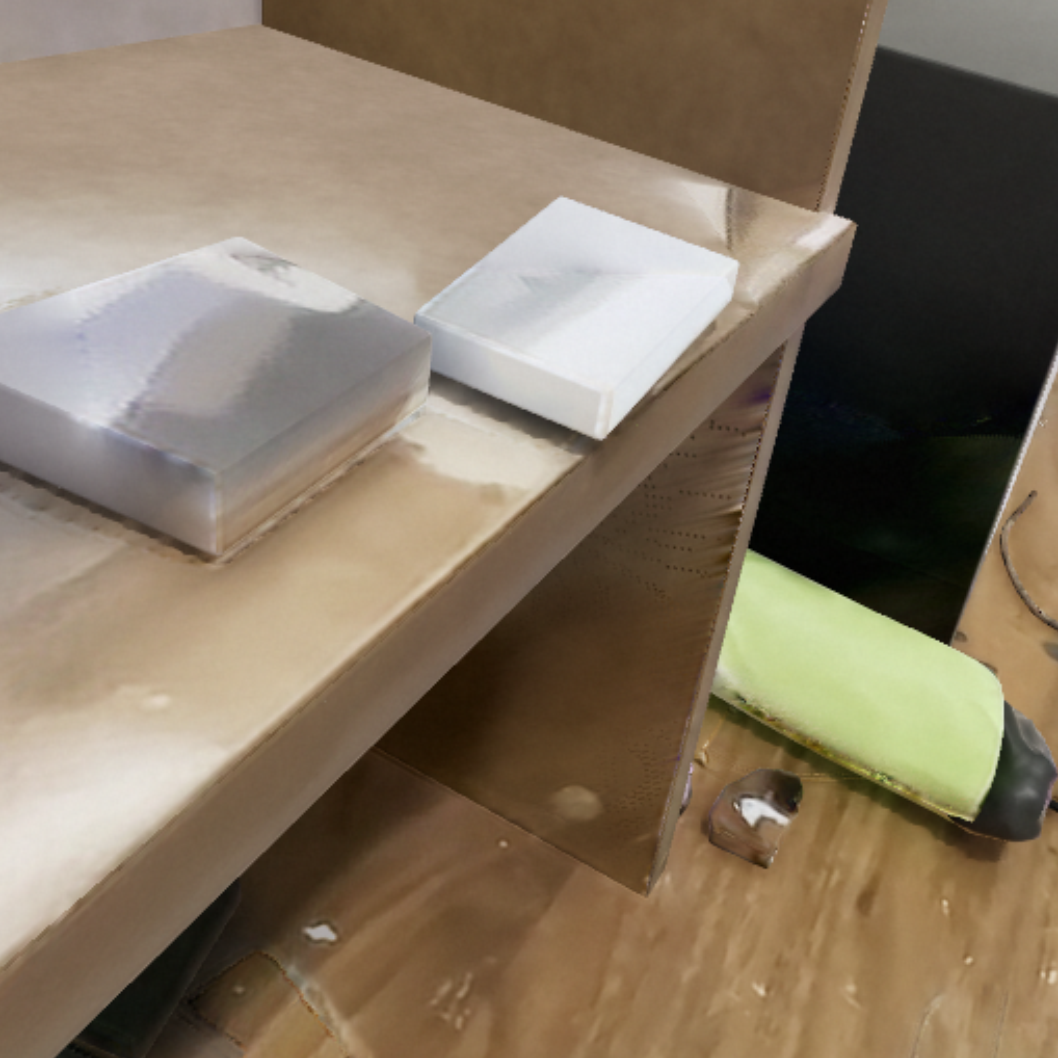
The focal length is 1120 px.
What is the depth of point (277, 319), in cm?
13.6
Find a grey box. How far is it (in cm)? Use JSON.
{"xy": [210, 385], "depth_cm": 12.2}
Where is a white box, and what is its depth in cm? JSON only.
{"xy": [545, 354], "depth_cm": 14.2}
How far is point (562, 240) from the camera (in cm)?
17.4
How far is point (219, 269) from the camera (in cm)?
14.5
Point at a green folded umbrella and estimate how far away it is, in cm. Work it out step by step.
Pixel: (847, 707)
Edge pixels: (870, 779), (941, 642)
Size in pixels = √((941 − 870)² + (779 − 642)²) = 154 px
True size ≈ 5.6 cm
Distance from the camera = focal length × true size ÷ size in pixels = 1120 × 5.6 ÷ 154 = 40.7 cm
